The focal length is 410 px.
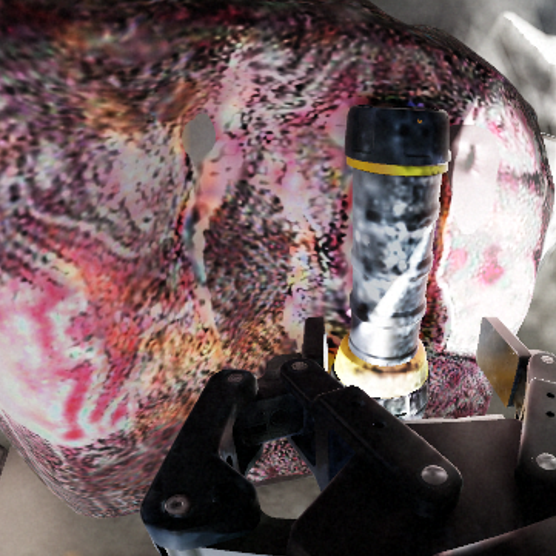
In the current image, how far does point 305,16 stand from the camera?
16.9cm

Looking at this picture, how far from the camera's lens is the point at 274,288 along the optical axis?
9.96 inches

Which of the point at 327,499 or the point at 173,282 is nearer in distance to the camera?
the point at 327,499

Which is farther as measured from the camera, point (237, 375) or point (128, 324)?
point (128, 324)

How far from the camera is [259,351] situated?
28.2 centimetres

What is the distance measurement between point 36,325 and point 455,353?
262 mm

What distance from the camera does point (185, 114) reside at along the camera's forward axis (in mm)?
180

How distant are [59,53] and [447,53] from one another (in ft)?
0.612

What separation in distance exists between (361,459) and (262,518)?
25mm

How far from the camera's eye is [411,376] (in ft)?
0.732

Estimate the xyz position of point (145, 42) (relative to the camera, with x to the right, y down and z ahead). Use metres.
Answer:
(-0.053, -0.094, 0.138)

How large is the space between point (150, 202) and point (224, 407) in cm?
11.5

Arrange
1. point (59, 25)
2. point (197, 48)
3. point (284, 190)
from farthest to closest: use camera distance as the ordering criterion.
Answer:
point (284, 190) > point (197, 48) > point (59, 25)

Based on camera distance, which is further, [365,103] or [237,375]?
[365,103]

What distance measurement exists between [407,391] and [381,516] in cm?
17.1

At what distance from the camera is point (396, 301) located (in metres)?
0.205

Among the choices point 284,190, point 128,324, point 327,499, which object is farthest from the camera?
point 284,190

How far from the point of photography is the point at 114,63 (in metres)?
0.134

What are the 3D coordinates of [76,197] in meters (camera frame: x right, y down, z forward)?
(-0.078, -0.034, 0.146)

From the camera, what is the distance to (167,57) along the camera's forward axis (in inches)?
5.98

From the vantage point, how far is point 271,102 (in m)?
0.193

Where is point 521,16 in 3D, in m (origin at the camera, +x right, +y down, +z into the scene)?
(0.161, -0.198, 0.217)

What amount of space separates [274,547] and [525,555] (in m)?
0.050
